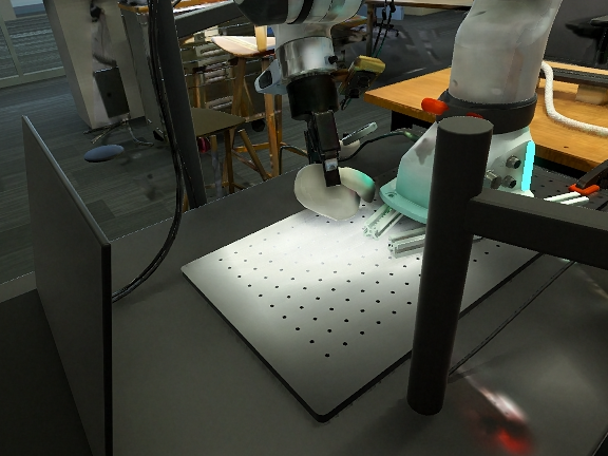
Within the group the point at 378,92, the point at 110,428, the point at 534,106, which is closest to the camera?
the point at 110,428

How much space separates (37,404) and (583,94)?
1.257m

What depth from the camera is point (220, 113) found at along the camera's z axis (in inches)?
79.17

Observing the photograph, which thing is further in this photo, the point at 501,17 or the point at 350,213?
the point at 350,213

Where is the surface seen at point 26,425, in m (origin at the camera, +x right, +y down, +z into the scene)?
(-0.264, 0.188, 0.416)

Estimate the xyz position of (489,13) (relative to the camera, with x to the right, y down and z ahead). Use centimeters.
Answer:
(23.3, -27.2, 59.3)

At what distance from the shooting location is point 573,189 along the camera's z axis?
29.34 inches

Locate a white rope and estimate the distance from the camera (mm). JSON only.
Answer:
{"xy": [588, 128], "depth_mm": 973}

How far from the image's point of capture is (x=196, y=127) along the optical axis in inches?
73.64

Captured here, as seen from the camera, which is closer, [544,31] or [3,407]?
[3,407]

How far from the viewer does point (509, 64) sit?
57.9 centimetres

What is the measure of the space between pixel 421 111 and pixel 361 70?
548mm

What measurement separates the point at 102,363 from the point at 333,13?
51.1cm

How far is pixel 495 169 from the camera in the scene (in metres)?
0.631

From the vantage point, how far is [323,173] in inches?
26.85

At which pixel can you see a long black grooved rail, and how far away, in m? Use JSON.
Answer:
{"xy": [594, 94], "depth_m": 1.110}

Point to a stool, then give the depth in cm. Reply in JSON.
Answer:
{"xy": [238, 46], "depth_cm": 196.6}

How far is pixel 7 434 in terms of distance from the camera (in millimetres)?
409

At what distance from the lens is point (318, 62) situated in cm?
65.7

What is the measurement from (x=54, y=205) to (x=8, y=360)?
22.0 cm

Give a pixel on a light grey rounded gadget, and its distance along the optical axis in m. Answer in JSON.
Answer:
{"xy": [309, 181], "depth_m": 0.678}
